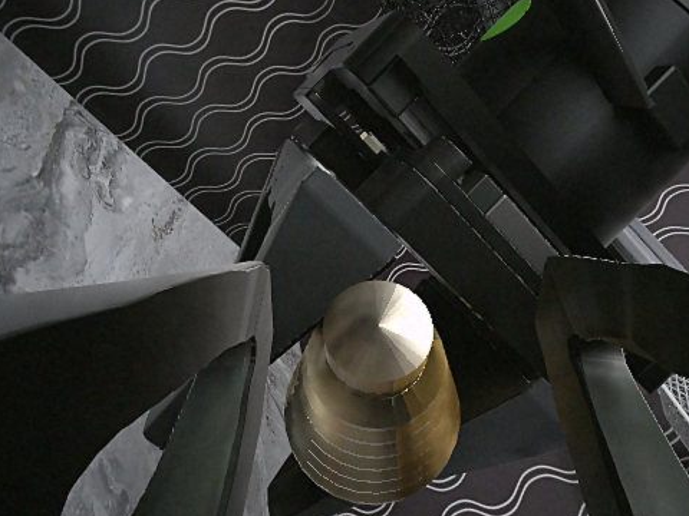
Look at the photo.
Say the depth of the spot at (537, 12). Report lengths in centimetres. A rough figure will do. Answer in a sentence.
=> The spot at (537, 12) sits 12 cm from the camera.
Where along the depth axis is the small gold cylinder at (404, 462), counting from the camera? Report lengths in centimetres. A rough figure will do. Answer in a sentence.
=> The small gold cylinder at (404, 462) is at a depth of 10 cm.
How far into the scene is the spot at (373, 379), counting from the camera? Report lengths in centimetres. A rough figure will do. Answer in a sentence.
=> Seen from the camera, the spot at (373, 379) lies at a depth of 8 cm.
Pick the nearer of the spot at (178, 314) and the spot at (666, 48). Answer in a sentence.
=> In the depth comparison of the spot at (178, 314) and the spot at (666, 48), the closer one is the spot at (178, 314).
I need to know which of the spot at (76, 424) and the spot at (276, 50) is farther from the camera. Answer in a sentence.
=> In terms of distance to the camera, between the spot at (76, 424) and the spot at (276, 50) the larger belongs to the spot at (276, 50).
